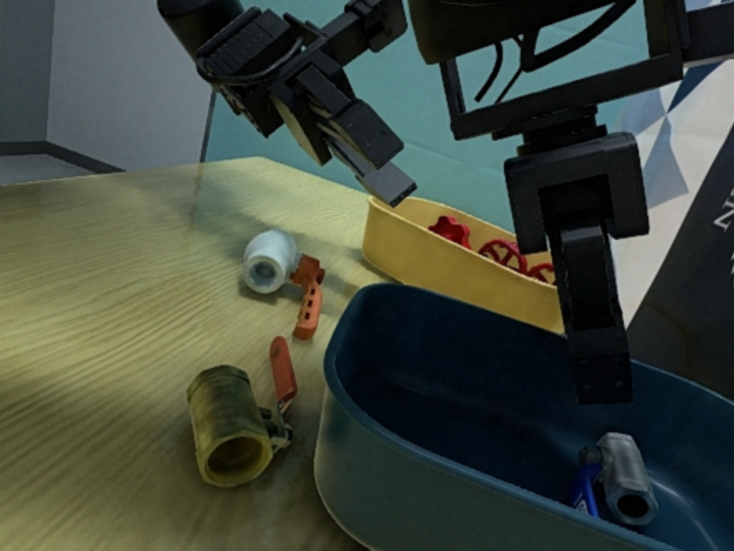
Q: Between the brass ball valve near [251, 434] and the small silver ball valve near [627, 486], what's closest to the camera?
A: the brass ball valve
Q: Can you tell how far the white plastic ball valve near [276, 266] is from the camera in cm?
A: 36.9 centimeters
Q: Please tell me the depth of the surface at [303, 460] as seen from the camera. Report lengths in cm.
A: 23.7 centimeters
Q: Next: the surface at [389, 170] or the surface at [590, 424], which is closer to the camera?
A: the surface at [590, 424]
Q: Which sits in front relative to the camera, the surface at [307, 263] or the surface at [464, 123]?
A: the surface at [464, 123]
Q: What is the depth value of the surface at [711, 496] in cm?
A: 29.1 centimeters
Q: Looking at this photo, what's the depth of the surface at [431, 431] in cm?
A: 28.9 centimeters
